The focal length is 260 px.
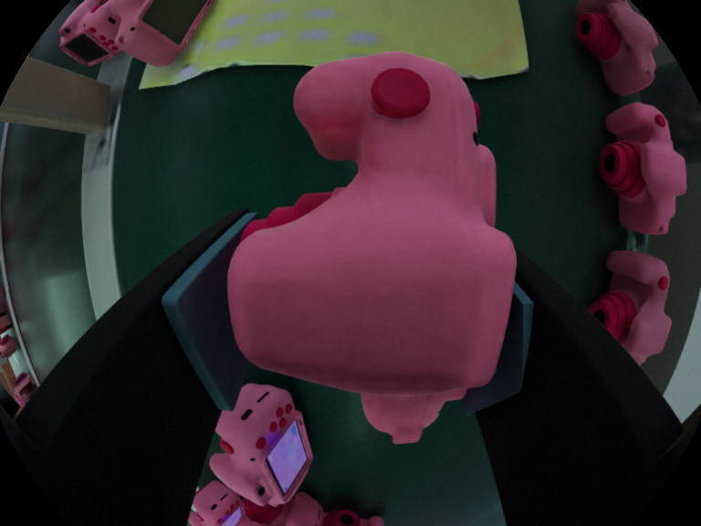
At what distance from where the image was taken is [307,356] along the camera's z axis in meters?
0.030

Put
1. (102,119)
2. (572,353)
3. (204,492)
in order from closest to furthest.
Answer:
(572,353), (102,119), (204,492)

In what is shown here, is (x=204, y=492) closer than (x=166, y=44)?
No

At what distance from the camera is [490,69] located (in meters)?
0.101

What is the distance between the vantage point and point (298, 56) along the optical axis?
4.10 inches

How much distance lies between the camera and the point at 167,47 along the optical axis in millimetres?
88

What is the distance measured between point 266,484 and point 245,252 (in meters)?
0.138

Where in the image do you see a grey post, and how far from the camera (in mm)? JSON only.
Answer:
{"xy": [95, 109], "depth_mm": 98}

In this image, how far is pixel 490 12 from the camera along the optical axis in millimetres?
91

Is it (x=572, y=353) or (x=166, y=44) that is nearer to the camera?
(x=572, y=353)

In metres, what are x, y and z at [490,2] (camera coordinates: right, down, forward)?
(0.087, -0.161, 0.089)

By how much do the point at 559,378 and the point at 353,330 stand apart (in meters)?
0.026

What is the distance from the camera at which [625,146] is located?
0.079m

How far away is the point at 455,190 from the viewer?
0.109 feet

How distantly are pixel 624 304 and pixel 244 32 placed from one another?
0.877 ft

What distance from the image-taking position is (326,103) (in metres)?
0.036

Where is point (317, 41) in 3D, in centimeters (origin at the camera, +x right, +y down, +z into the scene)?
(-1.7, -11.4, 10.2)

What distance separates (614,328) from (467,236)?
0.514ft
